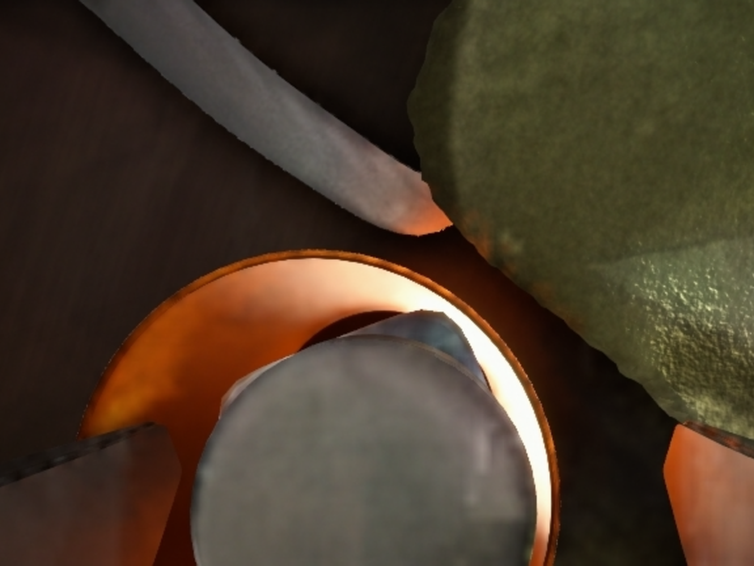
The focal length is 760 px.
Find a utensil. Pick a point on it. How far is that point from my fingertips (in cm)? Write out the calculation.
Where the fingertips would meet: at (421, 444), depth ≈ 11.2 cm
Utensil: at (189, 50), depth ≈ 20.2 cm
Forward = object depth - fingertip depth = 20.2 - 11.2 = 9.0 cm
Right of the fingertips ≈ -6.5 cm
Down from the fingertips ≈ -8.6 cm
Straight-line distance = sqrt(forward^2 + right^2 + down^2) = sqrt(9.0^2 + (-6.5)^2 + (-8.6)^2) = 14.0 cm
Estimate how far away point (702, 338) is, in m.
0.158
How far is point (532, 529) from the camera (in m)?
0.091
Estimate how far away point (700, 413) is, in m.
0.164
